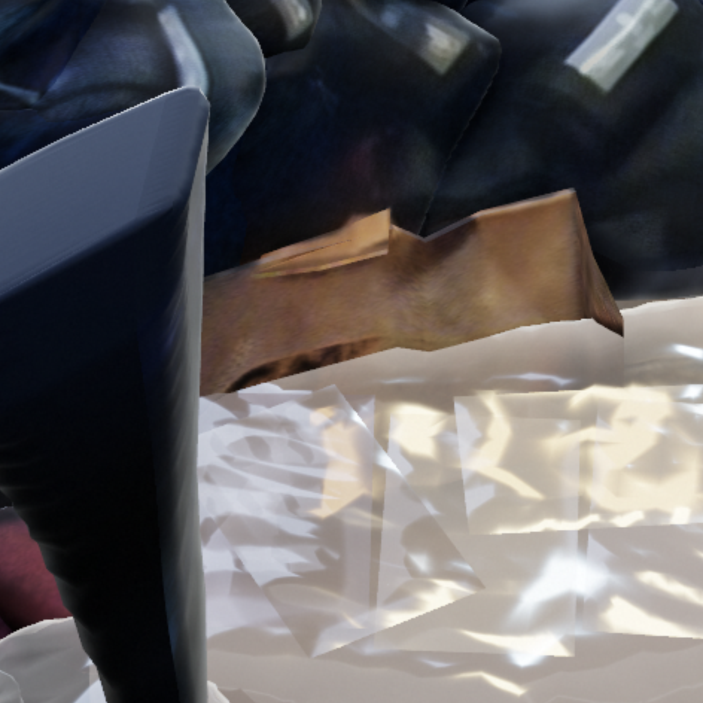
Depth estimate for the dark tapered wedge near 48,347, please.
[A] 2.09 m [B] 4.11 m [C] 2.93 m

A

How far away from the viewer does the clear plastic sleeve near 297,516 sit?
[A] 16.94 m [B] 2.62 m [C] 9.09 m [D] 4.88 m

B

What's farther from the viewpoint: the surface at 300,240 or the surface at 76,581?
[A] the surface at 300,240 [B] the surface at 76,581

A

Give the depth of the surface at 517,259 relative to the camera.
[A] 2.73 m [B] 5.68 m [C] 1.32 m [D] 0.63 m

A

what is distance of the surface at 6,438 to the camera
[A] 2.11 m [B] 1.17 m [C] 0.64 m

A

